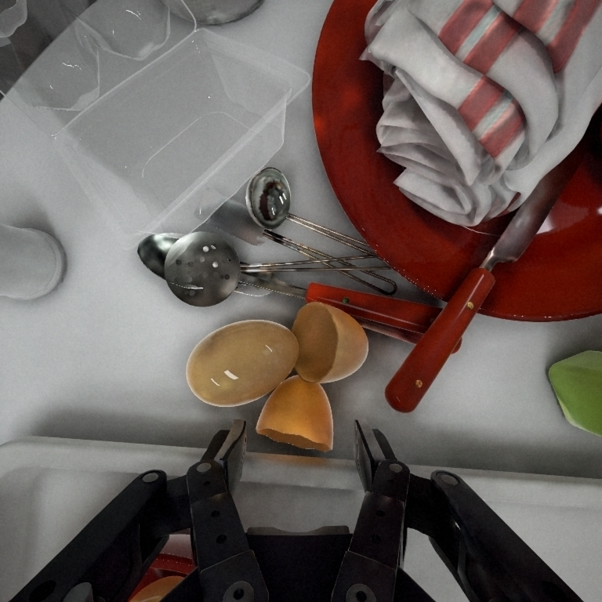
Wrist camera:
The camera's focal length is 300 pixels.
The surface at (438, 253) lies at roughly 17.5 centimeters from the camera.
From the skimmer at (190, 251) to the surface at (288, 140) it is 9.6 centimeters.
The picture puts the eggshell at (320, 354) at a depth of 18.7 centimeters.
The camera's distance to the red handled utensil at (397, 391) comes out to 14.3 centimeters.
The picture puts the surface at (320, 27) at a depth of 19.8 centimeters.
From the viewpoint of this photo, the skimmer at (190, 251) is 18.4 centimeters away.
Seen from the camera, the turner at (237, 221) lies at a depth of 19.0 centimeters.
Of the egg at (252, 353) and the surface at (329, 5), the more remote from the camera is the surface at (329, 5).
